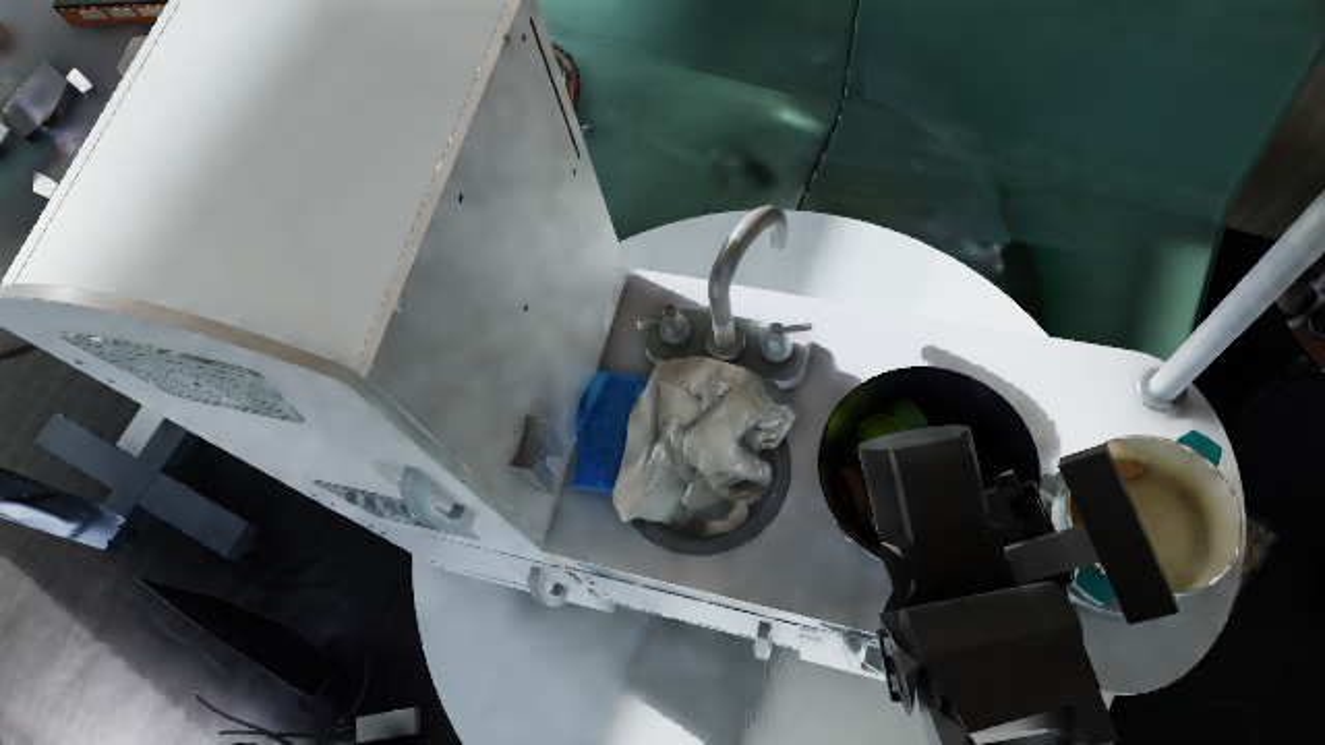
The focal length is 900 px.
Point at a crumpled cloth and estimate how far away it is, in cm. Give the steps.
Location: (698, 404)
Endpoints: (680, 531), (728, 364)
Size in the image = sqrt((728 - 680)^2 + (531 - 364)^2) = 174 px
Physical size: about 16.1 cm
Distance = focal length * physical size / size in the image = 900 * 16.1 / 174 = 83.3 cm
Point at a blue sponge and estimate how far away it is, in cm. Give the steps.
Location: (595, 433)
Endpoints: (583, 490), (619, 372)
Size in the image = sqrt((619 - 583)^2 + (490 - 372)^2) = 123 px
Physical size: about 11.7 cm
Distance = focal length * physical size / size in the image = 900 * 11.7 / 123 = 85.6 cm
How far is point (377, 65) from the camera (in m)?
0.573
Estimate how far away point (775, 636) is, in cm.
97.2
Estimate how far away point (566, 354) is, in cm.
79.1
